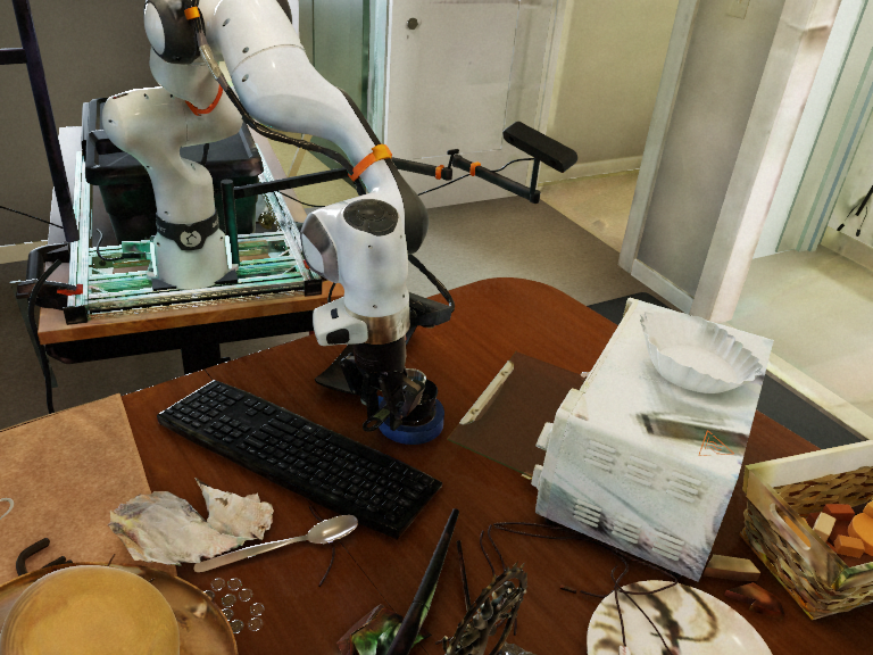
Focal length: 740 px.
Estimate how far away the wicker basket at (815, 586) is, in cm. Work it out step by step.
True span ≈ 20.8 cm
Edge pixels: (806, 452), (806, 613)
Span in pixels = 613 - 452 = 161 px
Distance from the camera = focal length × true span / span in pixels = 740 × 20.8 / 161 = 95.6 cm
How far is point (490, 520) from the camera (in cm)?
105.0
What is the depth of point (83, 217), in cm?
173.4
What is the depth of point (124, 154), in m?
1.629
